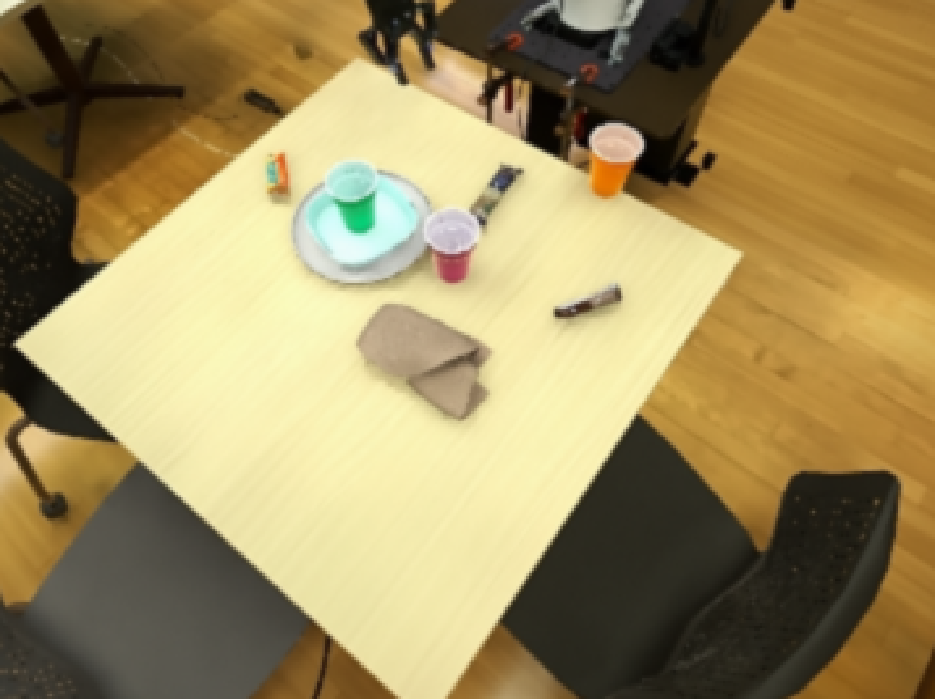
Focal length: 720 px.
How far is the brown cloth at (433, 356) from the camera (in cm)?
119.3
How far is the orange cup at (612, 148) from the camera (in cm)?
125.7
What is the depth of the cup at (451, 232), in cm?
123.2
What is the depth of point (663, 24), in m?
1.548
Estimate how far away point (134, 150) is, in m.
2.469
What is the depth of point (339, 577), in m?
1.007
